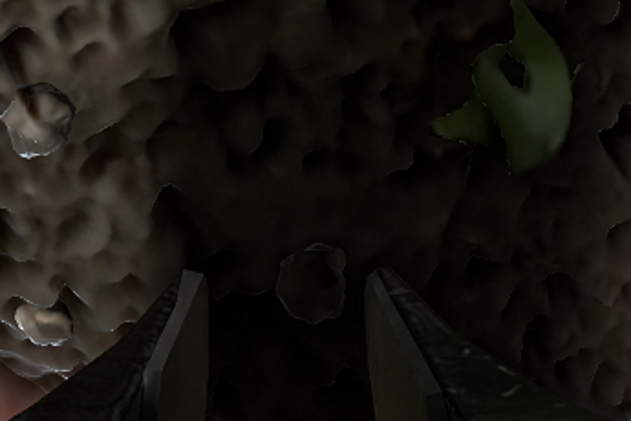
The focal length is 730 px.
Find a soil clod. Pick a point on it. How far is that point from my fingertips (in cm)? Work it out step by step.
Where the fingertips would meet: pixel (282, 265), depth ~ 14.1 cm
Soil clod: pixel (310, 301), depth ~ 14.0 cm
Ahead = object depth - fingertip depth = 14.0 - 14.1 = -0.1 cm
Right of the fingertips ~ 0.5 cm
Down from the fingertips ~ 0.7 cm
Total distance = sqrt(ahead**2 + right**2 + down**2) = sqrt((-0.1)**2 + 0.5**2 + 0.7**2) = 0.9 cm
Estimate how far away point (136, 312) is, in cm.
15.6
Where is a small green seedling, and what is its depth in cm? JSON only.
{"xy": [540, 123], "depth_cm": 13.3}
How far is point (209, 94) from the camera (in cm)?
14.3
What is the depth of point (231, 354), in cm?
15.6
